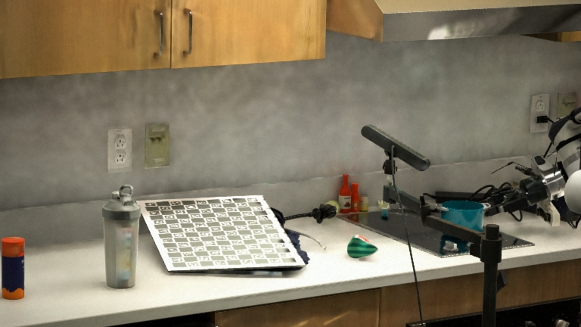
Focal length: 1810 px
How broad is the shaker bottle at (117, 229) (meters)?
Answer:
0.08 m
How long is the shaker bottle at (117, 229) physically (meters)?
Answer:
0.24 m
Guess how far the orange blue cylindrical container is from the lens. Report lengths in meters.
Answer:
4.08 m
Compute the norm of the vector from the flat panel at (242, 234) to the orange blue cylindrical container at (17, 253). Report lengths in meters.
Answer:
0.65 m
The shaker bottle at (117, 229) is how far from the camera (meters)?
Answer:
4.17 m
